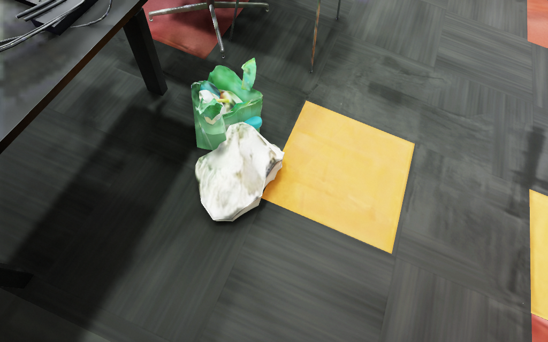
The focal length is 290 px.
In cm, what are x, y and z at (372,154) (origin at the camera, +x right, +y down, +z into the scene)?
(48.8, -8.1, 143.1)

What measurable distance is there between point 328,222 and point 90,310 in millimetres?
955

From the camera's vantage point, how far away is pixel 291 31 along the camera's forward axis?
68.92 inches

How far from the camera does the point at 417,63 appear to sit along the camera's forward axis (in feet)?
5.76

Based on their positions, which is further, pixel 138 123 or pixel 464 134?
pixel 464 134

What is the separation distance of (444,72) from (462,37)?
1.302ft

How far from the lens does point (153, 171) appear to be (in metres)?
1.27

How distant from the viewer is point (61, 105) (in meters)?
1.36

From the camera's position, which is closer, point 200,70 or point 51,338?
point 51,338

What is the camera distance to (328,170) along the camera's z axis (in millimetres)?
1365

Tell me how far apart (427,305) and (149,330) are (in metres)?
1.06

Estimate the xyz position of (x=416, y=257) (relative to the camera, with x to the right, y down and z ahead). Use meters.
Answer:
(0.610, 0.370, 1.232)

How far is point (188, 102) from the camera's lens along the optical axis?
4.730 ft

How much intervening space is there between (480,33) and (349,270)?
6.205ft

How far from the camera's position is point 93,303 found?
1.03 meters

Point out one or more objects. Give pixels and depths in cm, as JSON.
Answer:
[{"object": "chair", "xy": [311, 69], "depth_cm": 159.7}, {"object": "white bag", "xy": [222, 187], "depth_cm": 114.8}, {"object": "green carrier bag", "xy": [242, 101], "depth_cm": 125.2}]

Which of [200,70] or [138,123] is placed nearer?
[138,123]

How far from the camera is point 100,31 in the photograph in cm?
60.4
